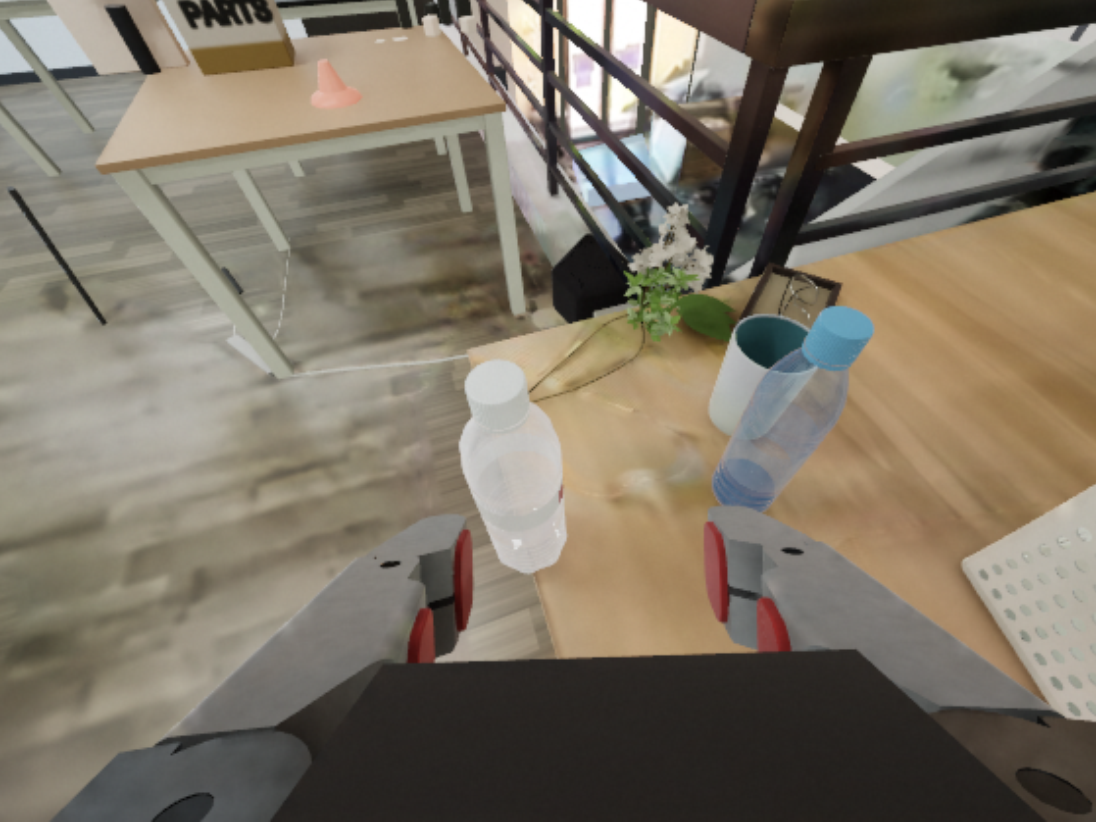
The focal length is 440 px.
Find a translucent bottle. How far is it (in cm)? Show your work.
Position in the image: (504, 499)
Opposite edges: (476, 502), (562, 479)
Span in the image = sqrt((562 - 476)^2 + (502 - 479)^2) = 89 px
Actual span ≈ 5.8 cm
Distance = focal length * actual span / span in the image = 440 * 5.8 / 89 = 28.7 cm
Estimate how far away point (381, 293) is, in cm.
180.6
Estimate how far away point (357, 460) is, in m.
1.32
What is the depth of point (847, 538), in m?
0.41
